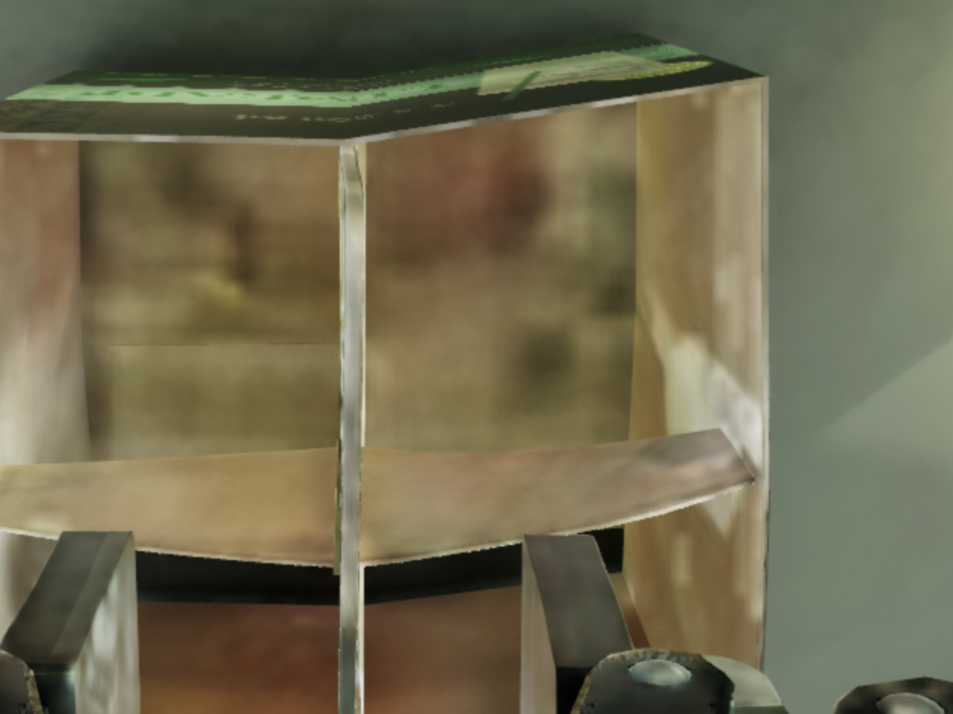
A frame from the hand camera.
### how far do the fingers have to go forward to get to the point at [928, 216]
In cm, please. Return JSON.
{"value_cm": 16.5}

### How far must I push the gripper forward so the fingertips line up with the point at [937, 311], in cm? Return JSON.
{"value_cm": 16.5}

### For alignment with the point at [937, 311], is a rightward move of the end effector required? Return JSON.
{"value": true}

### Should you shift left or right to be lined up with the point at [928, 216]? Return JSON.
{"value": "right"}

